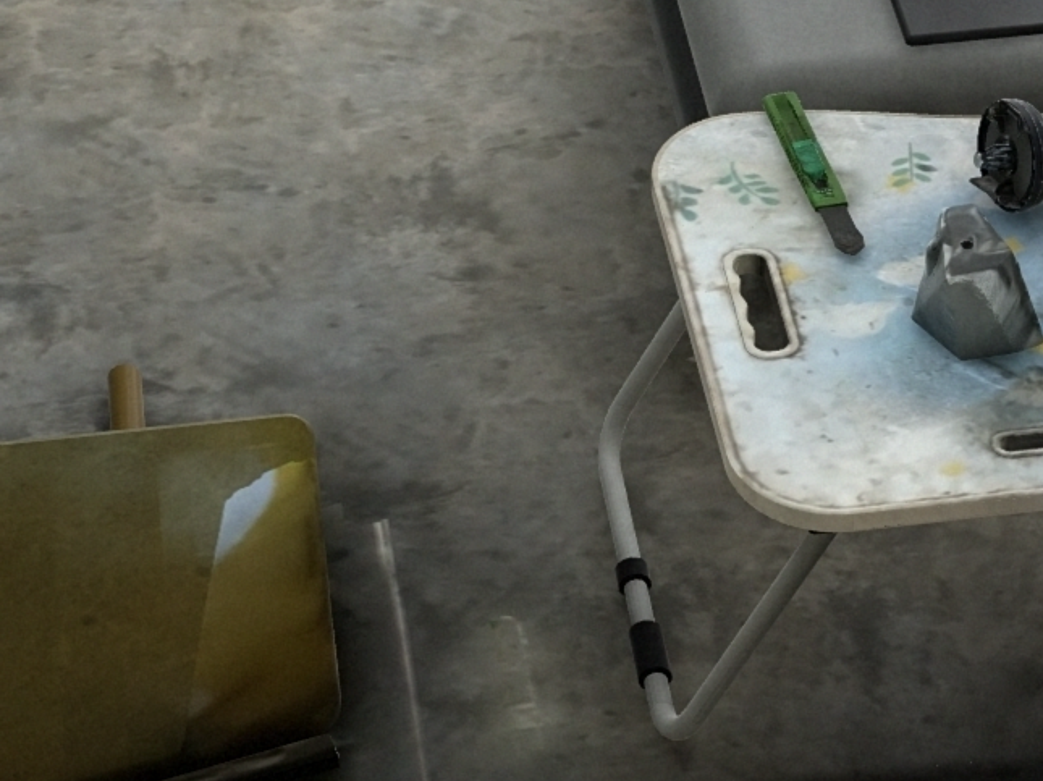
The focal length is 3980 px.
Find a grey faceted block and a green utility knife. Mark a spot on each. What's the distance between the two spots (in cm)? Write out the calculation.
Grey faceted block: at (954, 288), depth ≈ 242.5 cm
Green utility knife: at (819, 167), depth ≈ 258.7 cm
Difference in the image plane ≈ 10.5 cm
Depth difference = 258.7 - 242.5 = 16.2 cm
Total distance = √(difference in the image plane² + depth difference²) = √(10.5² + 16.2²) = 19.3 cm
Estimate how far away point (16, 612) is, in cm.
256.9
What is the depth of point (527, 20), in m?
3.157
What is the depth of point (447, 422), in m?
2.778
